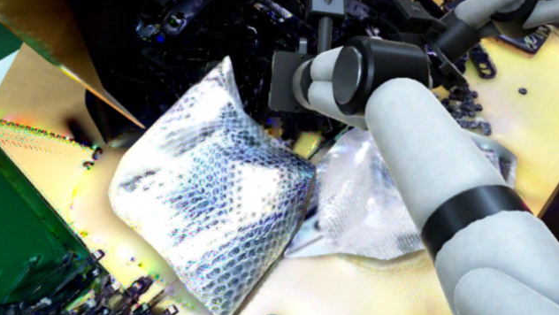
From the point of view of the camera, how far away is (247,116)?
0.661m

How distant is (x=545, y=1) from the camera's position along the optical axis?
0.590m

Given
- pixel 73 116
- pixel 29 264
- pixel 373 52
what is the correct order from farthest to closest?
pixel 73 116, pixel 29 264, pixel 373 52

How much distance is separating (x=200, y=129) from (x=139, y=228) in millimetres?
137

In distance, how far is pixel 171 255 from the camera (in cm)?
56.9

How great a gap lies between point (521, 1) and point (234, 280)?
460 millimetres

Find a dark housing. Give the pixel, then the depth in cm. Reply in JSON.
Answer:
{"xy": [481, 55], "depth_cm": 81.7}

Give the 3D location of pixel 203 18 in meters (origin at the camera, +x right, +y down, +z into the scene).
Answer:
(-0.105, -0.194, 0.706)

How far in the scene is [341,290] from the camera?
58.4 cm

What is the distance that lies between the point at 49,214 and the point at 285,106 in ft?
1.166

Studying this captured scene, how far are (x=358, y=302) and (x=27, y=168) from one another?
0.475 metres

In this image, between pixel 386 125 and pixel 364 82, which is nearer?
pixel 386 125

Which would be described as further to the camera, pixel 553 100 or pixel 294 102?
pixel 553 100

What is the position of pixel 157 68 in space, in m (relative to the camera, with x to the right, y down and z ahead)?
(-0.161, -0.118, 0.673)

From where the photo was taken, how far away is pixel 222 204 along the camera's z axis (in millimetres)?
577

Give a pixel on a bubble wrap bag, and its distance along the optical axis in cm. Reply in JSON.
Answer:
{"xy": [204, 145], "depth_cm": 61.3}

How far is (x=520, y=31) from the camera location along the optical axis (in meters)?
0.620

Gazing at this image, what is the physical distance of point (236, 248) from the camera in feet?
1.826

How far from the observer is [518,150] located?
0.701m
